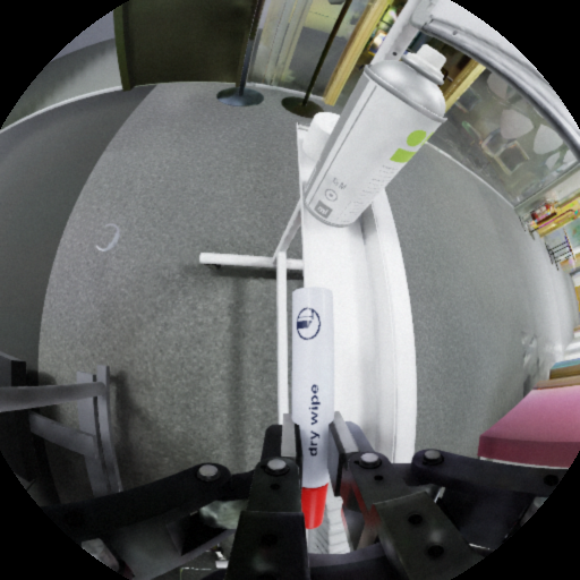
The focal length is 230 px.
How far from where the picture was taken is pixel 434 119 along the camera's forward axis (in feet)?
0.30

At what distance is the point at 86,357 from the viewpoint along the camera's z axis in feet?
1.99

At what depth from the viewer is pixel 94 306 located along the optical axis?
0.67m

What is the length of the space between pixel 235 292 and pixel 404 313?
725mm

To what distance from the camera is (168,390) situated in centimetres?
67.5

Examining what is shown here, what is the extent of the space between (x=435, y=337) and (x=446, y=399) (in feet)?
1.23

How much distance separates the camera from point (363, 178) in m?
0.15

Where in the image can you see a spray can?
[366, 129]

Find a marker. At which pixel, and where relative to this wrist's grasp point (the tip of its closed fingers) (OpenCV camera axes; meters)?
(315, 374), offset (0.000, -0.033, -0.007)

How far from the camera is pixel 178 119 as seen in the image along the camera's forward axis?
40.78 inches

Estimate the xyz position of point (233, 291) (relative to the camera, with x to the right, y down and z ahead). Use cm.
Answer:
(-21.1, 0.6, 84.2)

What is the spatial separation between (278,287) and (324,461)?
0.60m

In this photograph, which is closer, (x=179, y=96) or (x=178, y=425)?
(x=178, y=425)

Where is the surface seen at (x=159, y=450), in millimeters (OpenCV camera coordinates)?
(-477, 584, 592)

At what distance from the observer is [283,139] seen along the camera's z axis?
116.7 cm

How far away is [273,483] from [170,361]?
0.81 m

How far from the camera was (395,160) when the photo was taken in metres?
0.13

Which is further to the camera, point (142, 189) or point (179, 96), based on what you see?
point (179, 96)

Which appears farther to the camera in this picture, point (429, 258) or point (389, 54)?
point (429, 258)
